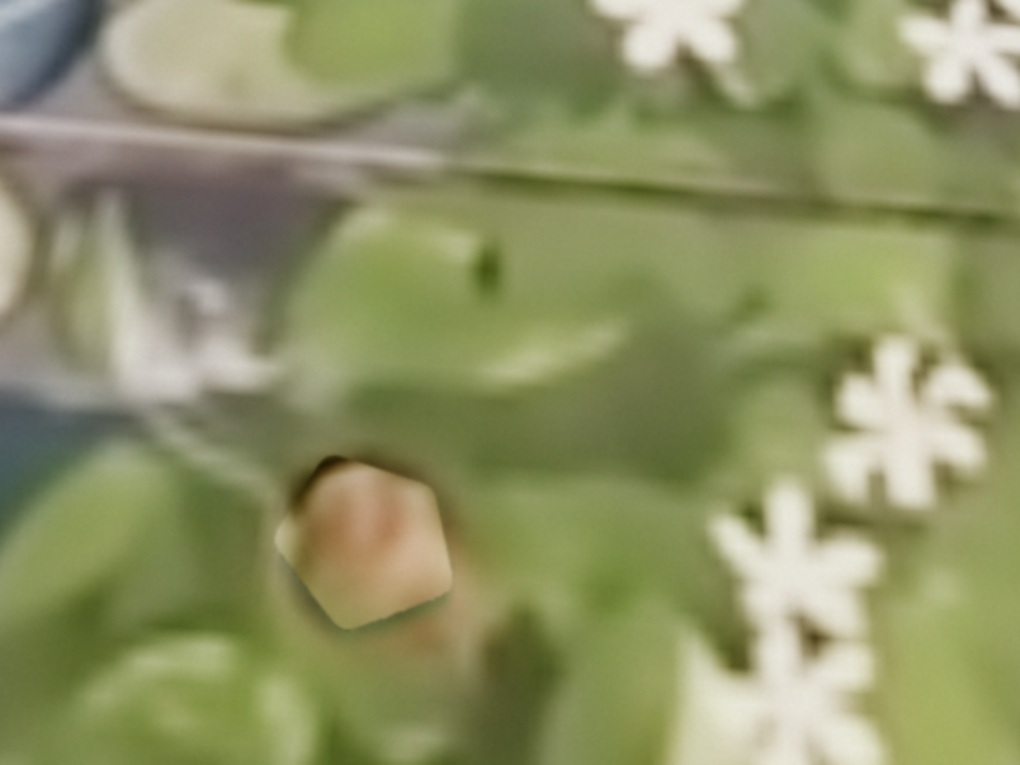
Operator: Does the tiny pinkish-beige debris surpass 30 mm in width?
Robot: No.
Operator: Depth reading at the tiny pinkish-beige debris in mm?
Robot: 140 mm.
